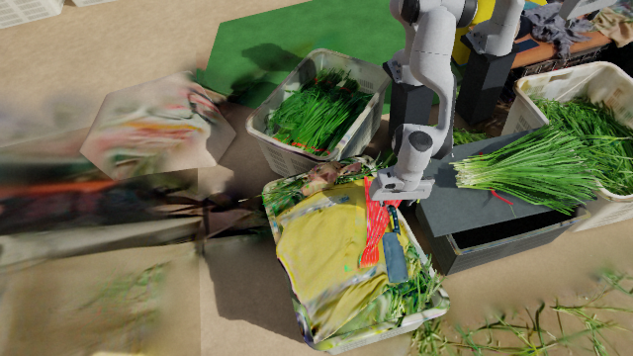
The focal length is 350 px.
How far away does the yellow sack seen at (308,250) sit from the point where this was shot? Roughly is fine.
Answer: Approx. 1.2 meters
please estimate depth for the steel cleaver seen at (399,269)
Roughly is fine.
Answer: Approx. 1.1 meters
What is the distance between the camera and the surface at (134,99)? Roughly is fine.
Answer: Approx. 2.2 meters
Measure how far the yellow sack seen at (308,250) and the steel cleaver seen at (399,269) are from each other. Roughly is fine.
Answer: Approx. 0.3 meters
